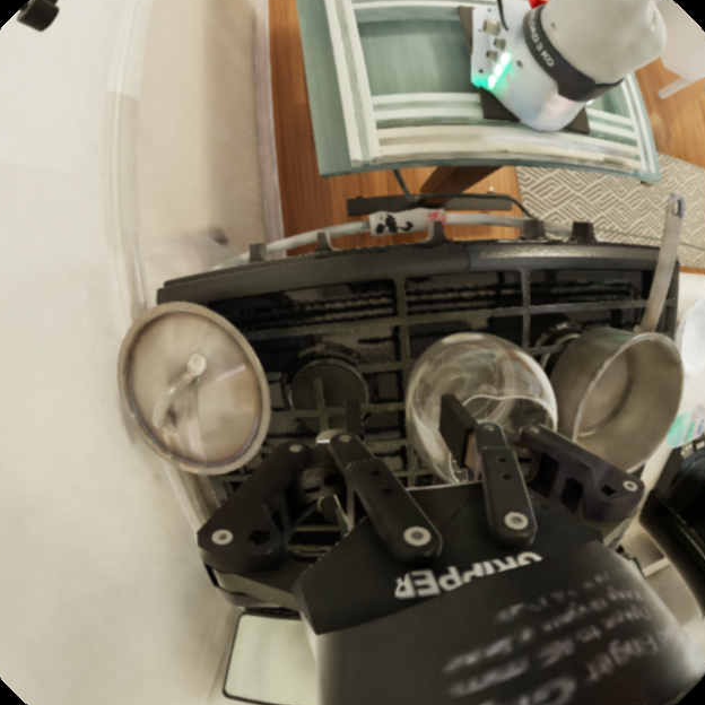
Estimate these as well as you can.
In camera coordinates, the hanging towel at (x=410, y=224) has a depth of 466 mm.
Of the spot at pixel (x=170, y=297) and the oven door handle at (x=363, y=226), the one sitting further away is the oven door handle at (x=363, y=226).
Along the camera's viewing axis, the spot at pixel (x=350, y=227) is 476 mm out.
Along the camera's viewing axis, the steel saucepan at (x=608, y=388) is 364 mm out.
